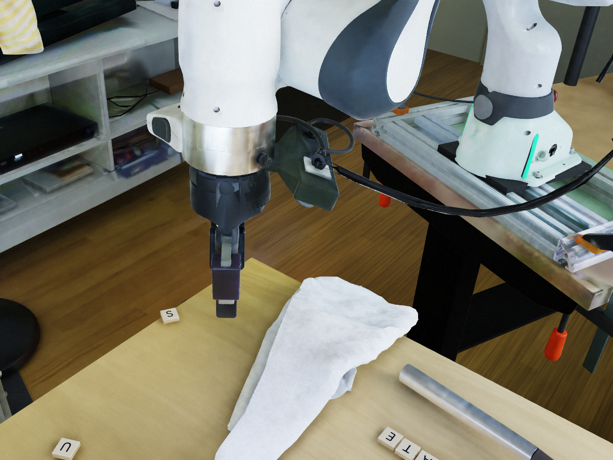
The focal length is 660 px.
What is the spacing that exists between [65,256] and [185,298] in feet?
1.471

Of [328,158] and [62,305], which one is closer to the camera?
[328,158]

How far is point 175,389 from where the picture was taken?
69.9 cm

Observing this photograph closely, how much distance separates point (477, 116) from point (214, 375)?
24.29 inches

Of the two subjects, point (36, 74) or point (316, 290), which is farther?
point (36, 74)

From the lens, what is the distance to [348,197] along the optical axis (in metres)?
2.552

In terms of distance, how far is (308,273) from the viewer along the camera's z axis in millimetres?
2124

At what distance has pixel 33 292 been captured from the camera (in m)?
1.952

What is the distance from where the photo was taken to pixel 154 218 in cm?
233.2

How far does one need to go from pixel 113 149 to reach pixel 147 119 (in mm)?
1691

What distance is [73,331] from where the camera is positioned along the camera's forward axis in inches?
71.81

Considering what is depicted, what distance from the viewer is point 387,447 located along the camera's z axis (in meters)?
0.653

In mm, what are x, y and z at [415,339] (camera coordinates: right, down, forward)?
(224, 225, 1344)

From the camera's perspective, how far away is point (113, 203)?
239.9 cm

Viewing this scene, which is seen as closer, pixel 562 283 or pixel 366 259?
pixel 562 283

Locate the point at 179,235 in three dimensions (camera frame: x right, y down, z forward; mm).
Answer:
(-436, 17, 2258)

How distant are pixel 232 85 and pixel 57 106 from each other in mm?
1849
